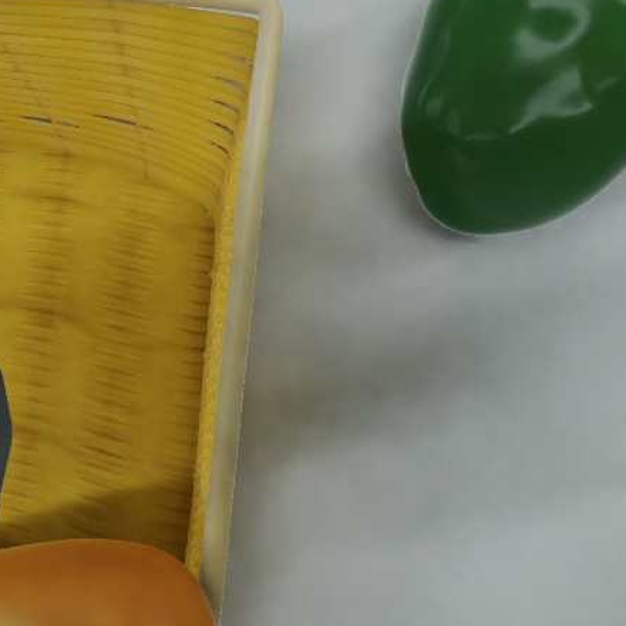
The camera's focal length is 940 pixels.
The range from the camera to the spot at (249, 474) is 33.8 centimetres.
The green pepper located at (510, 85) appears at a camera distance of 24.9 centimetres.
Comparing the spot at (66, 96) with the spot at (275, 17), the object at greater depth is the spot at (66, 96).
